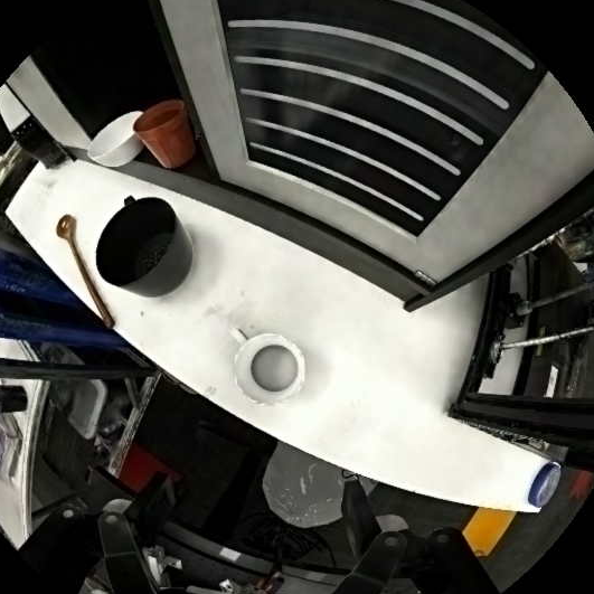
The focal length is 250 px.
Operator: Checking: how far is the white bowl at x=114, y=153 from my camera right now? Tell me briefly.
Robot: I'd say 258 millimetres.
Operator: How far is the orange cup at x=171, y=145 from me, looking through this camera? Tell me briefly.
Robot: 252 millimetres, roughly.
Operator: Looking from the camera, how much further away is the point at x=196, y=445 than the black container at x=123, y=253? Tell me briefly.
Robot: Around 710 millimetres, I think.
Operator: The white cup at x=270, y=380 is how far from the camera? Tell me briefly.
Robot: The white cup at x=270, y=380 sits about 294 millimetres away.
